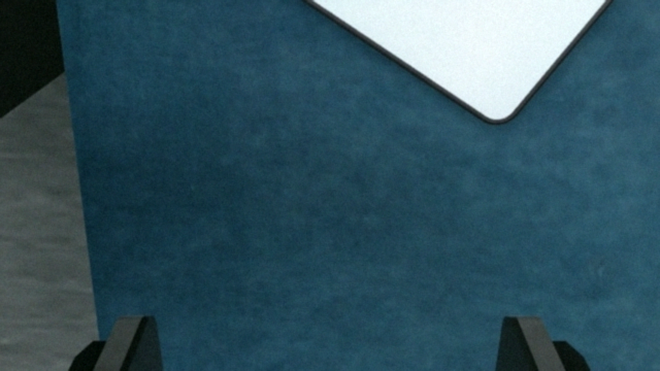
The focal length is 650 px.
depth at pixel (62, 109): 114.3 centimeters
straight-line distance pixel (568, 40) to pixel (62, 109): 100.4 centimeters
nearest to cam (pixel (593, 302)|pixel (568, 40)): pixel (568, 40)
